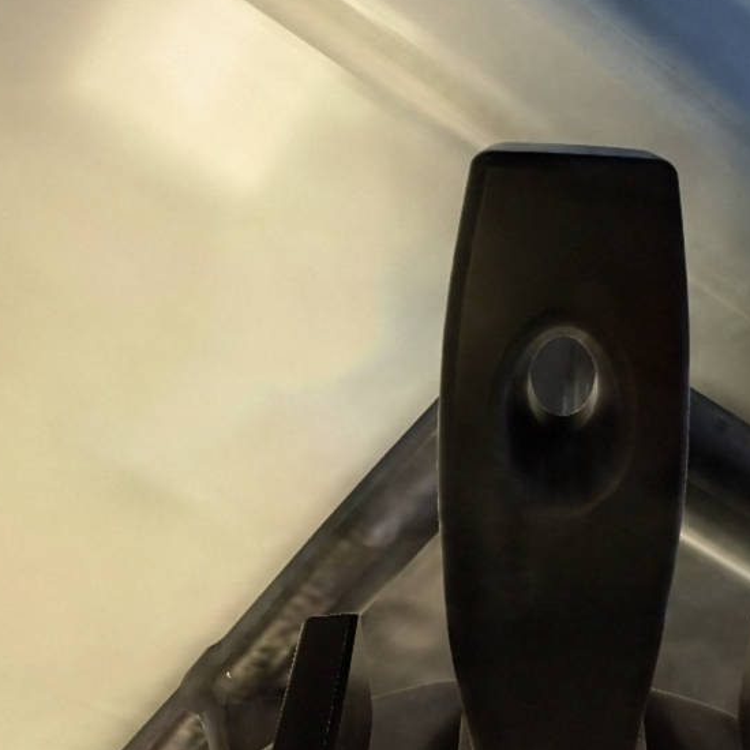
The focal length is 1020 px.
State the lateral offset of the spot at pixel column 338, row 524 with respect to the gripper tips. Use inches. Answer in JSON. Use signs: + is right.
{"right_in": -1.6}
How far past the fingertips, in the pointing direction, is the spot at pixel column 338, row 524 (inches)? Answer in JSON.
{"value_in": 2.0}
